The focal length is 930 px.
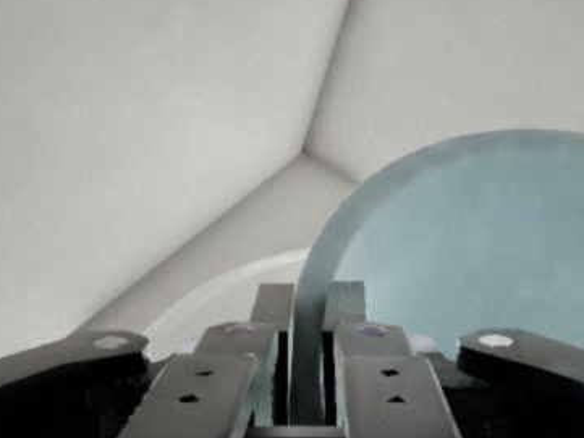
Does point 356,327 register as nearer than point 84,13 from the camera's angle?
Yes

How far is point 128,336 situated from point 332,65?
28.1 centimetres

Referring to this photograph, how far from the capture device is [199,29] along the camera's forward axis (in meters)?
0.28

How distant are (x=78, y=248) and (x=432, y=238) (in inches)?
4.19

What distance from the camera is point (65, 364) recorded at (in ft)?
0.43

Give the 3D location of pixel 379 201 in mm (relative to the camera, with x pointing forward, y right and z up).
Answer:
(208, 20, 4)

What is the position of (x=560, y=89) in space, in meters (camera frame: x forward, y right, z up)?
(0.367, 0.107, 0.052)

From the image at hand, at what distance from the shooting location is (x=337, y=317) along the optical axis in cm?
16.2

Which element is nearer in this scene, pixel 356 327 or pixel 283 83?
pixel 356 327

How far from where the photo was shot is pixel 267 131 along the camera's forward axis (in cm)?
37.9

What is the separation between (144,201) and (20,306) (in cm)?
5.8

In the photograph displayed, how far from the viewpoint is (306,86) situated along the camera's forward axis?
397 millimetres

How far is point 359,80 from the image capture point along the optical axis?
1.331 ft

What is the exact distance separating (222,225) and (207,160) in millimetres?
42

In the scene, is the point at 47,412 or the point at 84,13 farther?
the point at 84,13

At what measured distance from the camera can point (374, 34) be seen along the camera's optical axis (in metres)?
0.39

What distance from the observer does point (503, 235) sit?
251 millimetres

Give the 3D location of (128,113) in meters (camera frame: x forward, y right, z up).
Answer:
(0.265, -0.046, 0.030)

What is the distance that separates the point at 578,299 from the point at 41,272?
15.2 cm

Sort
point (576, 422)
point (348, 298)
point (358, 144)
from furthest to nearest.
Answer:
point (358, 144), point (348, 298), point (576, 422)

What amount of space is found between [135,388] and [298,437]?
0.03 m

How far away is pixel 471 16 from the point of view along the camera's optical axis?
0.37 m

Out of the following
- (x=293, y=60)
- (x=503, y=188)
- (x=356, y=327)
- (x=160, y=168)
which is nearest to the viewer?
(x=356, y=327)
